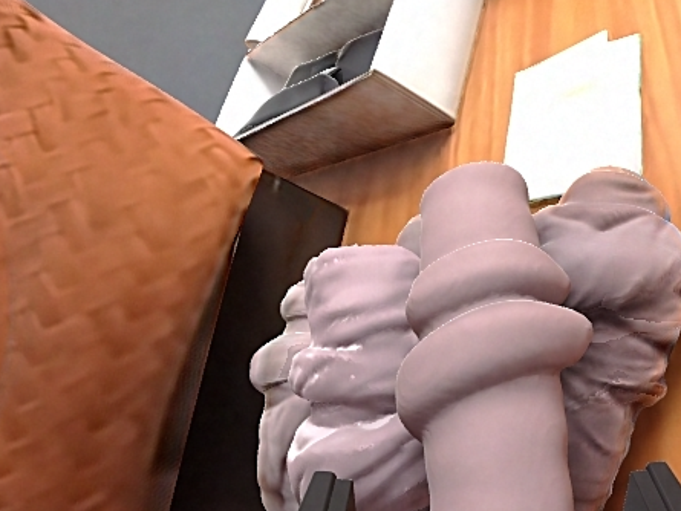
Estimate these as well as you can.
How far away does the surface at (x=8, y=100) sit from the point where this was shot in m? 0.195 m.
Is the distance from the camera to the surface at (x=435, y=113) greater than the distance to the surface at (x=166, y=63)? Nope.
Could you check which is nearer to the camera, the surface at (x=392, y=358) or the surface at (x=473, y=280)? The surface at (x=473, y=280).
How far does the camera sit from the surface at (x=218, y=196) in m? 0.245 m.
